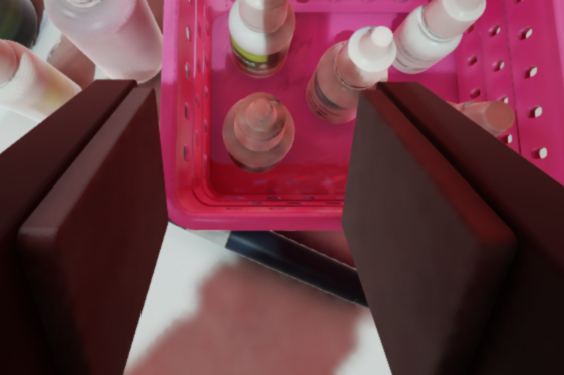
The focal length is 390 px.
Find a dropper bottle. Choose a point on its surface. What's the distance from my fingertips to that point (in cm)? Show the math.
Where the fingertips would meet: at (255, 160), depth: about 6.8 cm
Dropper bottle: at (271, 55), depth: about 17.1 cm
Ahead = object depth - fingertip depth = 17.1 - 6.8 = 10.3 cm
Right of the fingertips: about 0.9 cm
Down from the fingertips: about -4.2 cm
Distance = sqrt(ahead^2 + right^2 + down^2) = sqrt(10.3^2 + 0.9^2 + (-4.2)^2) = 11.2 cm
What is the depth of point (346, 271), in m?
0.177
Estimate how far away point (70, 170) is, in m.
0.038
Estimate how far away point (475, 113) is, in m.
0.131
